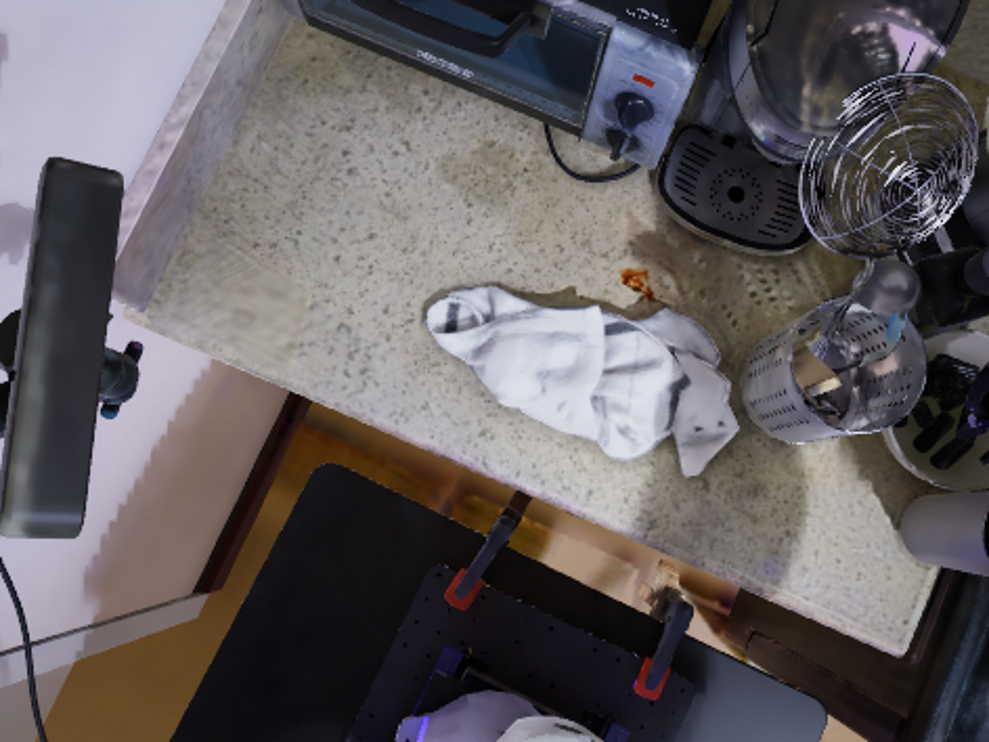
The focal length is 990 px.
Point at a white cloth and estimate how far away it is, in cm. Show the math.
Location: (539, 353)
Edge pixels: (433, 337), (729, 403)
Size in the image = √((729 − 433)² + (403 − 337)²) = 303 px
Physical size ≈ 29.6 cm
Depth = focal length × physical size ÷ size in the image = 990 × 29.6 ÷ 303 = 96.7 cm
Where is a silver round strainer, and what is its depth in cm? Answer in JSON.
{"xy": [969, 124], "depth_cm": 73.8}
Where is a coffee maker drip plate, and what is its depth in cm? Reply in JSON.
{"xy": [761, 172], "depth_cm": 101.6}
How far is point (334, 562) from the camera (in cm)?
101.2
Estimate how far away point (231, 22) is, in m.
0.894
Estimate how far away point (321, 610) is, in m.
1.006
